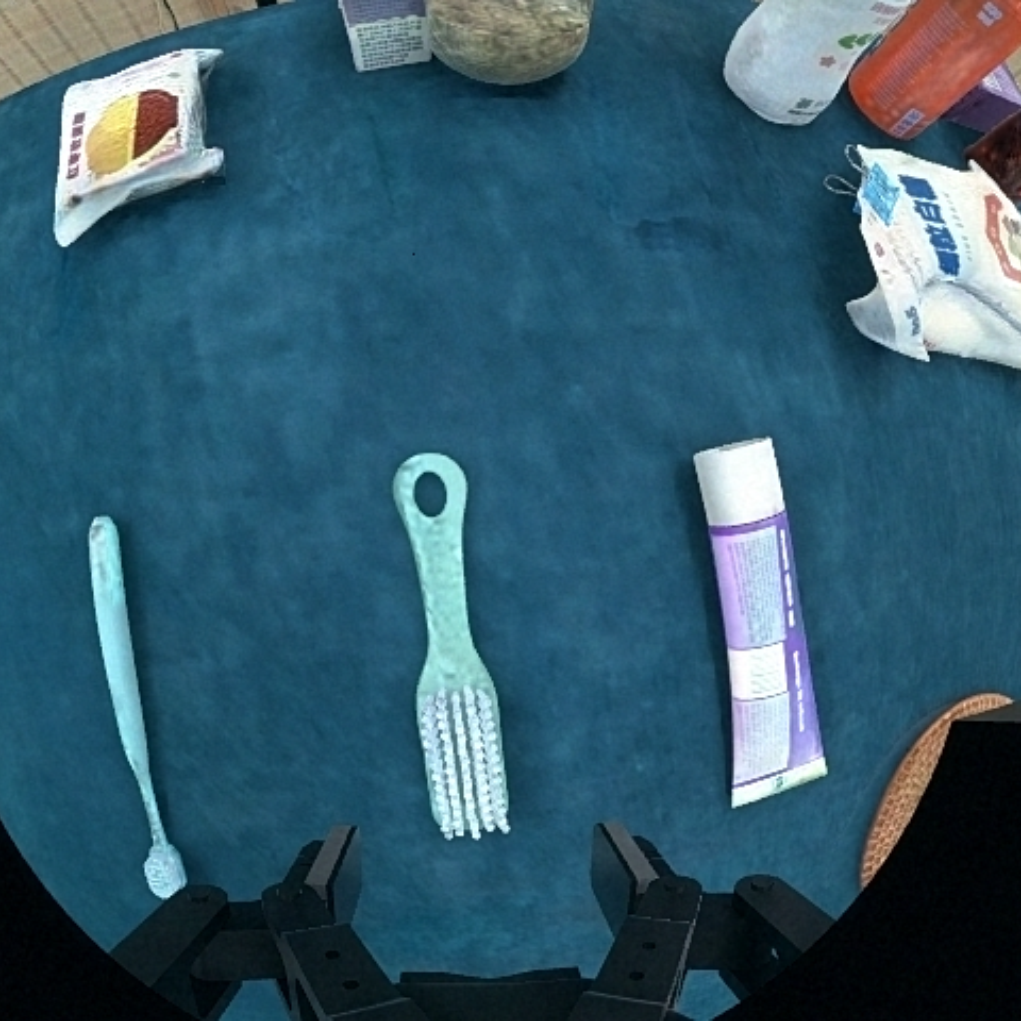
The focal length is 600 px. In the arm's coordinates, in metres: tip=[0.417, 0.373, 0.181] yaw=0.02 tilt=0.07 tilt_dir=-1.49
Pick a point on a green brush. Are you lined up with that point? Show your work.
Green brush: pixel (464, 711)
Going straight down, the gripper lands at: (468, 745)
Error right in the image ≈ -0.002 m
Error up in the image ≈ 0.015 m
Image right, in the arm's axes = (cos(yaw), sin(yaw)) = (cos(0.02), sin(0.02)) = (1.000, 0.020)
Image up, in the arm's axes = (-sin(yaw), cos(yaw)) = (-0.020, 1.000)
Move = error right × image right + error up × image up = -0.002 × (1.000, 0.020) + 0.015 × (-0.020, 1.000) = (-0.002, 0.015) m
Goal = tip + move = (0.417, 0.373) + (-0.002, 0.015) = (0.415, 0.388) m
Distance to move = √((-0.002)² + 0.015²) = 0.015 m
Lined up (within 0.02 m)? 0.015 < 0.02, so yes
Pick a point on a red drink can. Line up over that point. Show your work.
Red drink can: pixel (898, 105)
Going straight down, the gripper lands at: (468, 745)
Error right in the image ≈ 0.253 m
Error up in the image ≈ 0.335 m
Image right, in the arm's axes = (cos(yaw), sin(yaw)) = (cos(0.02), sin(0.02)) = (1.000, 0.020)
Image up, in the arm's axes = (-sin(yaw), cos(yaw)) = (-0.020, 1.000)
Move = error right × image right + error up × image up = 0.253 × (1.000, 0.020) + 0.335 × (-0.020, 1.000) = (0.246, 0.340) m
Goal = tip + move = (0.417, 0.373) + (0.246, 0.340) = (0.663, 0.713) m
Distance to move = √(0.246² + 0.340²) = 0.420 m
Already lined up (within 0.02 m)? 0.420 ≥ 0.02, so no
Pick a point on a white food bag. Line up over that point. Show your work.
White food bag: pixel (934, 286)
Going straight down, the gripper lands at: (468, 745)
Error right in the image ≈ 0.231 m
Error up in the image ≈ 0.209 m
Image right, in the arm's axes = (cos(yaw), sin(yaw)) = (cos(0.02), sin(0.02)) = (1.000, 0.020)
Image up, in the arm's axes = (-sin(yaw), cos(yaw)) = (-0.020, 1.000)
Move = error right × image right + error up × image up = 0.231 × (1.000, 0.020) + 0.209 × (-0.020, 1.000) = (0.227, 0.214) m
Goal = tip + move = (0.417, 0.373) + (0.227, 0.214) = (0.644, 0.587) m
Distance to move = √(0.227² + 0.214²) = 0.312 m
Already lined up (within 0.02 m)? 0.312 ≥ 0.02, so no
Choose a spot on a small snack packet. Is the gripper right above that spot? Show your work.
Small snack packet: pixel (158, 118)
Going straight down, the gripper lands at: (468, 745)
Error right in the image ≈ -0.149 m
Error up in the image ≈ 0.287 m
Image right, in the arm's axes = (cos(yaw), sin(yaw)) = (cos(0.02), sin(0.02)) = (1.000, 0.020)
Image up, in the arm's axes = (-sin(yaw), cos(yaw)) = (-0.020, 1.000)
Move = error right × image right + error up × image up = -0.149 × (1.000, 0.020) + 0.287 × (-0.020, 1.000) = (-0.155, 0.284) m
Goal = tip + move = (0.417, 0.373) + (-0.155, 0.284) = (0.262, 0.657) m
Distance to move = √((-0.155)² + 0.284²) = 0.324 m
Lined up (within 0.02 m)? 0.324 ≥ 0.02, so no
